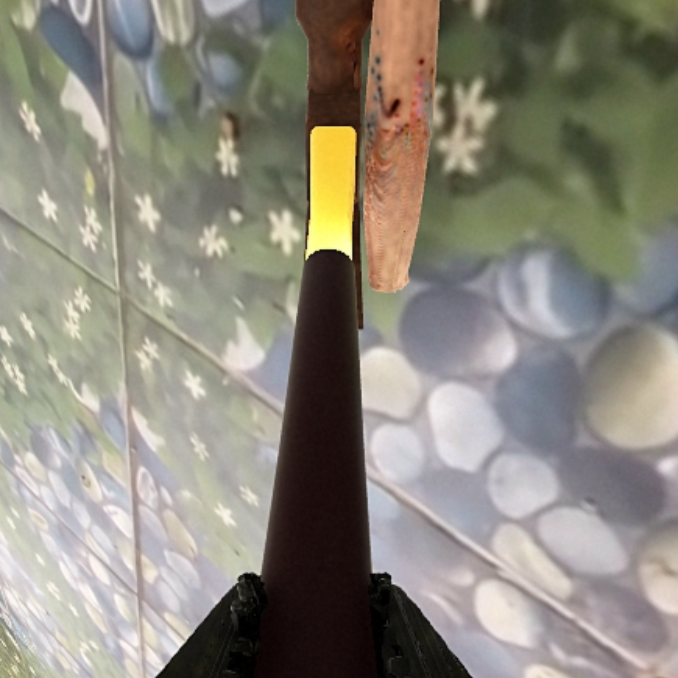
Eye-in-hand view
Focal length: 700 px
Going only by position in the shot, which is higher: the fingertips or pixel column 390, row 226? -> Pixel column 390, row 226
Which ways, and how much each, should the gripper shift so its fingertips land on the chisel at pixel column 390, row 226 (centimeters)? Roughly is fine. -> Right 3cm, up 0cm, forward 21cm
